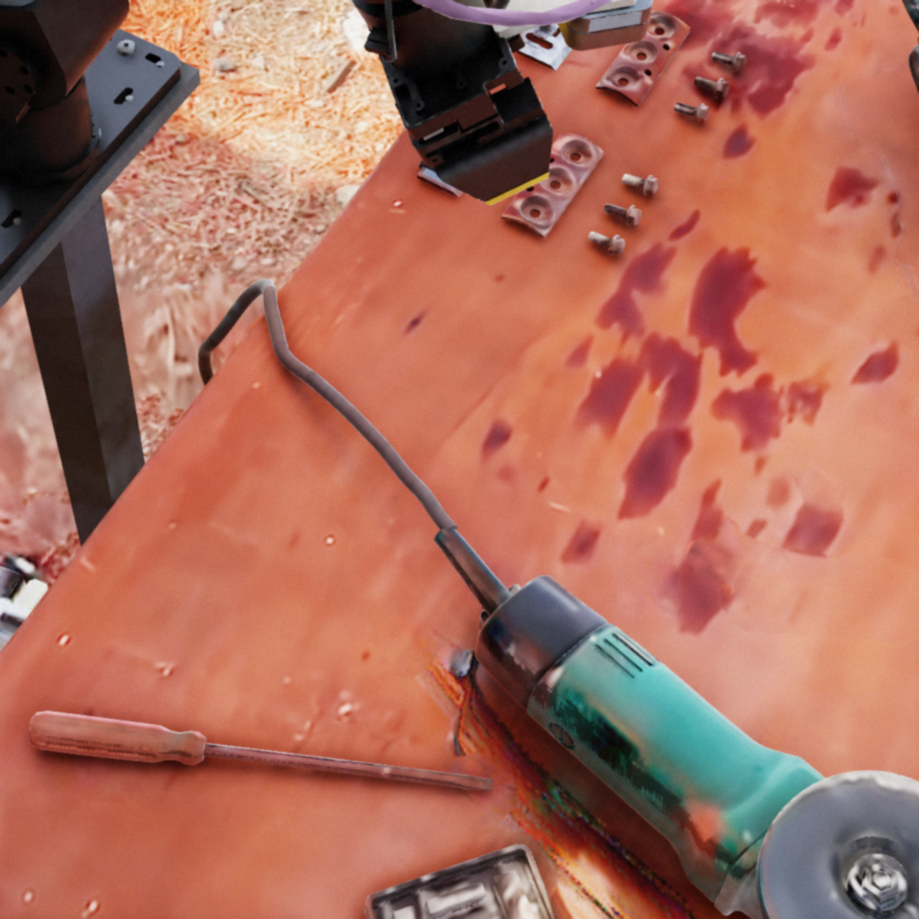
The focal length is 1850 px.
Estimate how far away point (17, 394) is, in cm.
191.7
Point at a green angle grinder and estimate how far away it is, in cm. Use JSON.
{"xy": [666, 756], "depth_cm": 85.5}
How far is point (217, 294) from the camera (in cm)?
201.1
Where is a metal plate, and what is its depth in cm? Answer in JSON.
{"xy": [590, 157], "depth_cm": 112.0}
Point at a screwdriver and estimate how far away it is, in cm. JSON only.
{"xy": [72, 733], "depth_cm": 88.4}
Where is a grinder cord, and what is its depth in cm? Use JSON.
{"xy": [424, 494], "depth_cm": 93.7}
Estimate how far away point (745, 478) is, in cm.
100.6
